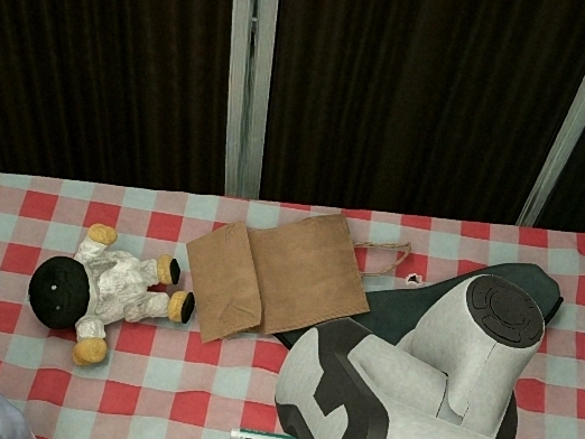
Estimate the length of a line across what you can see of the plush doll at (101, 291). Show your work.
Actual size ~ 16.9 cm
Edges: (41, 321), (172, 257)
Apparent size = sqrt((172 - 41)**2 + (321 - 257)**2) = 146 px
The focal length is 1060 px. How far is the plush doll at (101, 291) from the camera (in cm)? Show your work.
Depth = focal length * actual size / apparent size = 1060 * 16.9 / 146 = 122.7 cm
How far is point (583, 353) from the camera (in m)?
1.36
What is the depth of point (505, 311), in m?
0.81
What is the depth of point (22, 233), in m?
1.33
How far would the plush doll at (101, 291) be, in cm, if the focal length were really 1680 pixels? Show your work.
Depth = focal length * actual size / apparent size = 1680 * 16.9 / 146 = 194.5 cm
